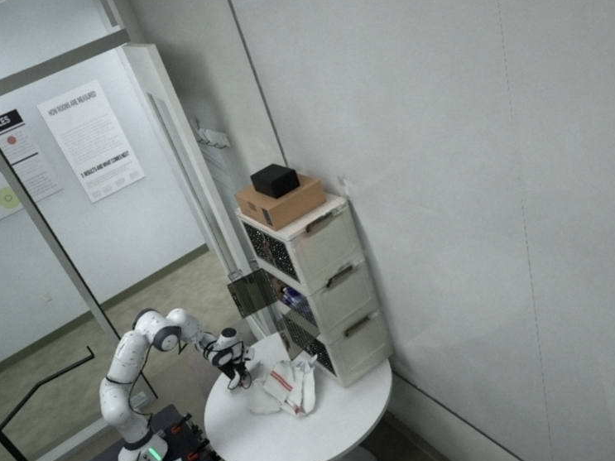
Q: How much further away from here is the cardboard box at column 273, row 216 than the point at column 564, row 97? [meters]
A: 0.86 metres
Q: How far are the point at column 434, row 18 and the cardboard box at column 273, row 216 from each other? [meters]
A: 0.93 metres
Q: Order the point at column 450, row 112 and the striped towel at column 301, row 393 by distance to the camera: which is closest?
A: the point at column 450, row 112
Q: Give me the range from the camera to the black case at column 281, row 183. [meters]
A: 2.00 metres
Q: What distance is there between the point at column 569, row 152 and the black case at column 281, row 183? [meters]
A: 1.07 metres
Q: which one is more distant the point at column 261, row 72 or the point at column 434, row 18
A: the point at column 261, row 72
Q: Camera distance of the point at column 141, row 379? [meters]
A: 3.66 metres
